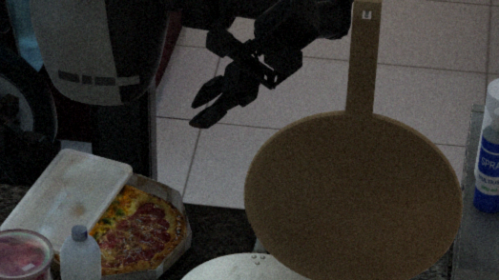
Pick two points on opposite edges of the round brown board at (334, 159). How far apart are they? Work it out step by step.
Actual size ~ 35.3 cm
Edge pixels: (243, 198), (411, 127)
Size in the image = sqrt((411 - 243)**2 + (198 - 127)**2) = 182 px
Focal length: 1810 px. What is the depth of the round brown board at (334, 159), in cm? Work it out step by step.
Depth = focal length * actual size / size in the image = 1810 * 35.3 / 182 = 351.1 cm
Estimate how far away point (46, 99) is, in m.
5.247
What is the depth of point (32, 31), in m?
5.295
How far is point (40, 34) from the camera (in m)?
3.974
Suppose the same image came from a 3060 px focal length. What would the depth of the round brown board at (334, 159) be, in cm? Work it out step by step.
Depth = focal length * actual size / size in the image = 3060 * 35.3 / 182 = 593.5 cm
